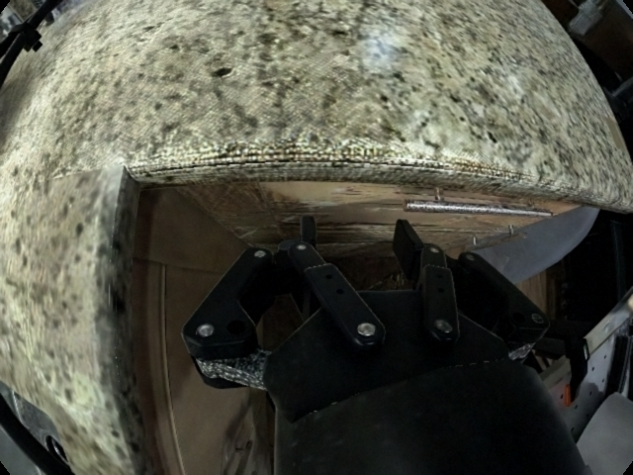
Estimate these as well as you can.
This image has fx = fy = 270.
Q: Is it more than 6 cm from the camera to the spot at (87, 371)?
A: Yes.
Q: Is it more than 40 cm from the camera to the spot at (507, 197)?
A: No.
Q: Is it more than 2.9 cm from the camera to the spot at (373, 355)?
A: Yes.
